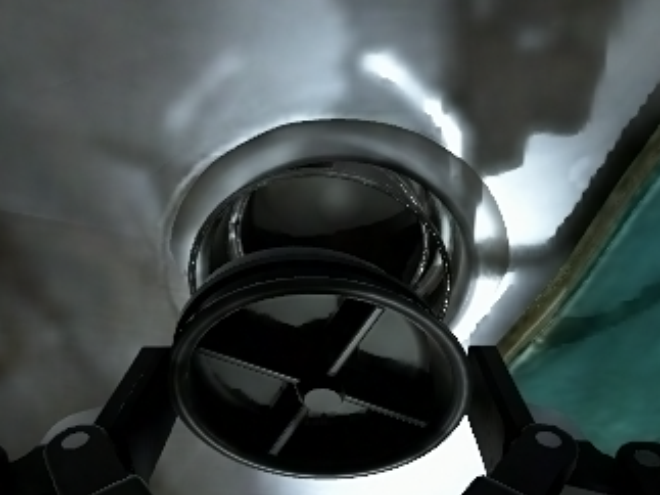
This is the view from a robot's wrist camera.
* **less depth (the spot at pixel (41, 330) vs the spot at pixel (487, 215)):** the spot at pixel (487, 215)
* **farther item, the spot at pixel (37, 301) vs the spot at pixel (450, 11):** the spot at pixel (37, 301)
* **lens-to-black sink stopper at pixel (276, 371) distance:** 14 centimeters
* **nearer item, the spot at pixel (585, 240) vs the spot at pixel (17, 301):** the spot at pixel (585, 240)
